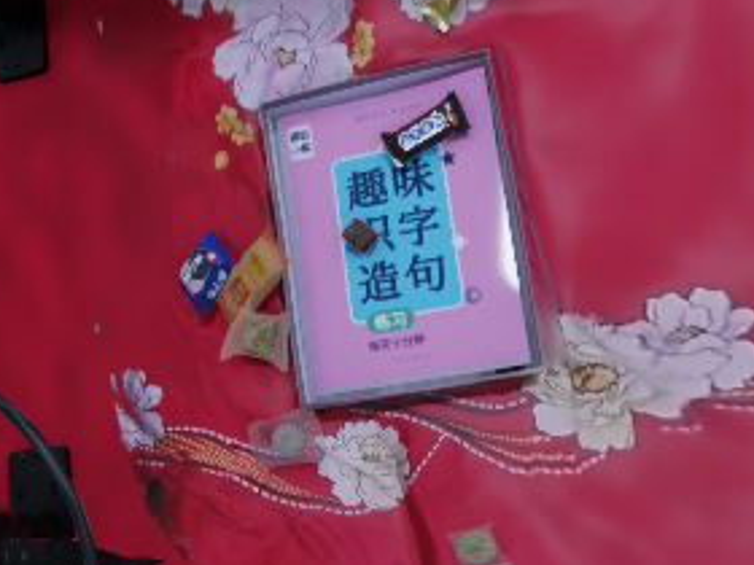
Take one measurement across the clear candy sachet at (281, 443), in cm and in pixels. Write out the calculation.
Actual size ≈ 7.3 cm
Endpoints: (253, 452), (323, 430)
Size in pixels = √((323 − 253)² + (452 − 430)²) = 73 px
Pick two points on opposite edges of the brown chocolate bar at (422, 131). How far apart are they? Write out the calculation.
Actual size ≈ 8.1 cm
Endpoints: (387, 151), (462, 109)
Size in pixels = √((462 − 387)² + (151 − 109)²) = 86 px
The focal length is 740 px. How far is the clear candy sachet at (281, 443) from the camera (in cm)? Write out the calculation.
Distance = focal length × actual size / size in pixels = 740 × 7.3 / 73 = 74.0 cm
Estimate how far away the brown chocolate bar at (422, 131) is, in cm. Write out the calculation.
Distance = focal length × actual size / size in pixels = 740 × 8.1 / 86 = 69.7 cm
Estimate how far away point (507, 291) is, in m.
0.694
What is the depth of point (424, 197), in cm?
72.4
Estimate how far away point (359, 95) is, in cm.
75.1
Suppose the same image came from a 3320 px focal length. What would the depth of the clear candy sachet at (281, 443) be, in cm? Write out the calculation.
Distance = focal length × actual size / size in pixels = 3320 × 7.3 / 73 = 332.0 cm
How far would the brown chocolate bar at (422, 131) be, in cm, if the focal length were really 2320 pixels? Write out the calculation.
Distance = focal length × actual size / size in pixels = 2320 × 8.1 / 86 = 218.5 cm
